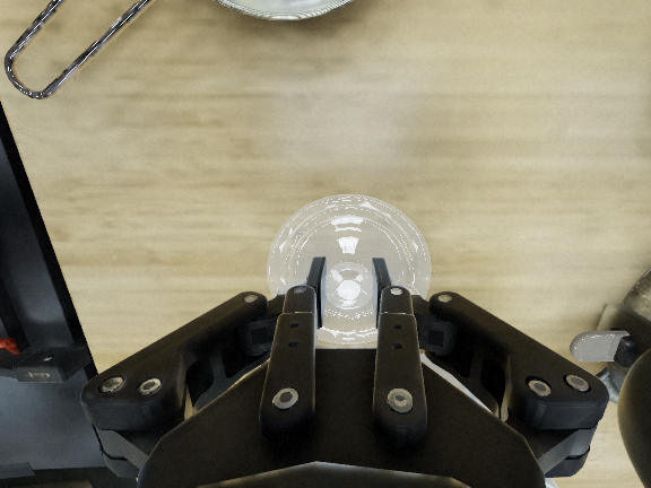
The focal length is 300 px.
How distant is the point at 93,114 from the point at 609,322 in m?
0.312

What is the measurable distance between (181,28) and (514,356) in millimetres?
190

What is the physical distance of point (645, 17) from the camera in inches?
5.00

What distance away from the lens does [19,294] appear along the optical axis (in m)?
0.296

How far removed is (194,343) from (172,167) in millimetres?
110

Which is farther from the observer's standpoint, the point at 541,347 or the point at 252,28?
the point at 252,28

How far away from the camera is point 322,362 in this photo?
88 mm

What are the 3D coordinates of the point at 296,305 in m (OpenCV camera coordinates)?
(-0.010, 0.023, 0.113)

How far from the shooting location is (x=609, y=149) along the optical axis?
0.147m

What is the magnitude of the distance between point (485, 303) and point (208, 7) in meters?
0.215

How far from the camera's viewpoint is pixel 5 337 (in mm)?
297

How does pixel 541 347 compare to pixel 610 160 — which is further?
pixel 610 160

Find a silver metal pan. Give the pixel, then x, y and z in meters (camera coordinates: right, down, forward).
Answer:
(60, 80), at (-0.109, -0.068, 0.139)

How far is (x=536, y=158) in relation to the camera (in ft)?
0.498

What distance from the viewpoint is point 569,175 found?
15.3 centimetres

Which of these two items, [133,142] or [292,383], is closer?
[292,383]

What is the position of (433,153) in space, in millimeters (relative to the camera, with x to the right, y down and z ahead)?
(58, -48, 156)

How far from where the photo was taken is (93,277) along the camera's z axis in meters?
0.199
